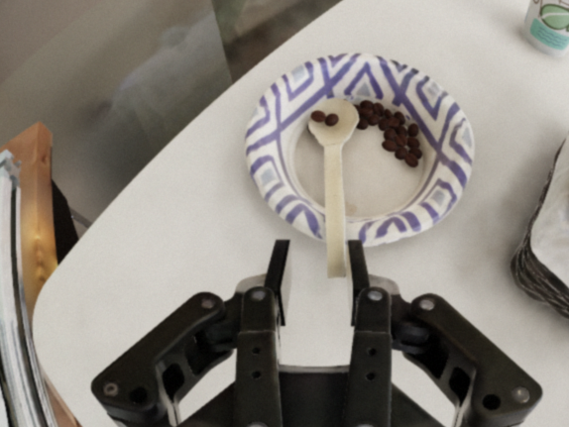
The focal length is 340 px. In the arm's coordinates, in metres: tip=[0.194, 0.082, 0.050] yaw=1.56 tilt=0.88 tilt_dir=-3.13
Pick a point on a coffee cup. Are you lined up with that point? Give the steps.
Coffee cup: pixel (549, 26)
Spot straight below the gripper: (322, 278)
Offset right in the image ≈ 0.237 m
Offset up in the image ≈ 0.231 m
Image right, in the arm's axes = (cos(yaw), sin(yaw)) = (cos(1.56), sin(1.56)) = (0.011, 1.000)
Image up, in the arm's axes = (-sin(yaw), cos(yaw)) = (-1.000, 0.011)
Move = offset right × image right + offset up × image up = 0.237 × (0.011, 1.000) + 0.231 × (-1.000, 0.011) = (-0.228, 0.240) m
Goal = tip + move = (0.194, 0.082) + (-0.228, 0.240) = (-0.034, 0.322) m
Distance to move = √((-0.228)² + 0.240²) = 0.331 m
Lined up (within 0.02 m)? 0.331 ≥ 0.02, so no
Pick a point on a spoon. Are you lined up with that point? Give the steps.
Spoon: pixel (347, 126)
Spot straight below the gripper: (322, 278)
Offset right in the image ≈ 0.018 m
Offset up in the image ≈ 0.107 m
Image right, in the arm's axes = (cos(yaw), sin(yaw)) = (cos(1.56), sin(1.56)) = (0.011, 1.000)
Image up, in the arm's axes = (-sin(yaw), cos(yaw)) = (-1.000, 0.011)
Move = offset right × image right + offset up × image up = 0.018 × (0.011, 1.000) + 0.107 × (-1.000, 0.011) = (-0.107, 0.019) m
Goal = tip + move = (0.194, 0.082) + (-0.107, 0.019) = (0.087, 0.101) m
Distance to move = √((-0.107)² + 0.019²) = 0.109 m
Lined up (within 0.02 m)? 0.109 ≥ 0.02, so no
